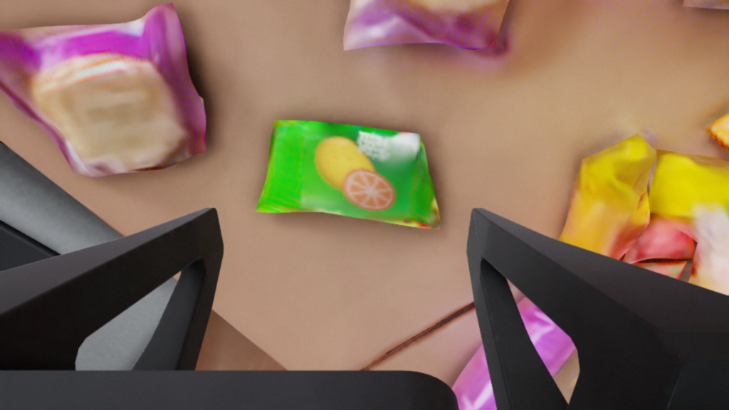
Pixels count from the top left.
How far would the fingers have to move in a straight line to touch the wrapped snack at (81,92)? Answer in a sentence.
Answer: Right now, the wrapped snack at (81,92) is 9cm from the gripper tips.
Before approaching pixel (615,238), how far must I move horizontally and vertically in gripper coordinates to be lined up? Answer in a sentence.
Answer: The sideways and vertical offset from the gripper's axis to pixel (615,238) is 10cm right and 3cm down.
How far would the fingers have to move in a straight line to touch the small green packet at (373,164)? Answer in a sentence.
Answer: Right now, the small green packet at (373,164) is 4cm from the gripper tips.
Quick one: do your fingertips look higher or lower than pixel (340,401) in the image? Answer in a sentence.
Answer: The fingertips are higher in the image.
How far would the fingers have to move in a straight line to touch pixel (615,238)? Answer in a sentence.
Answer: Right now, pixel (615,238) is 11cm from the gripper tips.
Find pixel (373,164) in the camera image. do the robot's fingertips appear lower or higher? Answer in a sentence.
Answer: The robot's fingertips are lower in the camera image.
